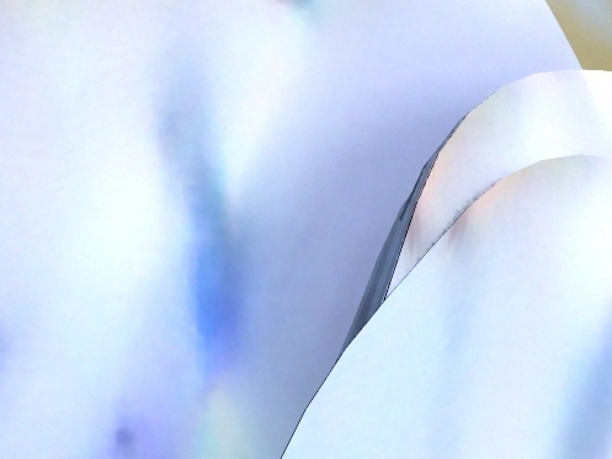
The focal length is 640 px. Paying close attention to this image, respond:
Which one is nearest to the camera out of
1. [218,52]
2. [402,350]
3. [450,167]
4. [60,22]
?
[402,350]

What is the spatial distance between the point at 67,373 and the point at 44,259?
30 millimetres

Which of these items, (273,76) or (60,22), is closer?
(60,22)

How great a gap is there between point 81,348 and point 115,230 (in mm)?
33

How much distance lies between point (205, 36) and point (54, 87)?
2.17 inches

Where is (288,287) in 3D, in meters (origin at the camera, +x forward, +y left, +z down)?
(0.182, 0.005, 0.017)

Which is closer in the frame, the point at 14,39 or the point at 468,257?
the point at 468,257

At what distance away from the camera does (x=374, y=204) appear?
0.208m

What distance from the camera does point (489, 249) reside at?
0.153 metres

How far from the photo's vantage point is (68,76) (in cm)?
17.4

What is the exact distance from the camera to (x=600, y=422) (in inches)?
5.94

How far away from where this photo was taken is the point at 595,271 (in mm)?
171

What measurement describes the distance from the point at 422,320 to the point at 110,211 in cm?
8.7

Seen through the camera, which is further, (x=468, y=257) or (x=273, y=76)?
(x=273, y=76)

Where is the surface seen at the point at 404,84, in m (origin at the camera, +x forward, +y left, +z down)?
(0.236, -0.038, -0.055)

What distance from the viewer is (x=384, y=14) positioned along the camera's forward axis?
0.809ft

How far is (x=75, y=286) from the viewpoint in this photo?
0.154 meters

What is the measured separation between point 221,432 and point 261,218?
0.063m

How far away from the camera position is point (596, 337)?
161 mm

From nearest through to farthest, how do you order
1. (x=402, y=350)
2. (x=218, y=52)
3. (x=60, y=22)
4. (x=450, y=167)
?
(x=402, y=350)
(x=450, y=167)
(x=60, y=22)
(x=218, y=52)

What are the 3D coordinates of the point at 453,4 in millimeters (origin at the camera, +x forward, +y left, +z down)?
(273, -68, -103)

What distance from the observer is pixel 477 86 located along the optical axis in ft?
0.842

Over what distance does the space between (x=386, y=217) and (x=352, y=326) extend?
0.061 metres
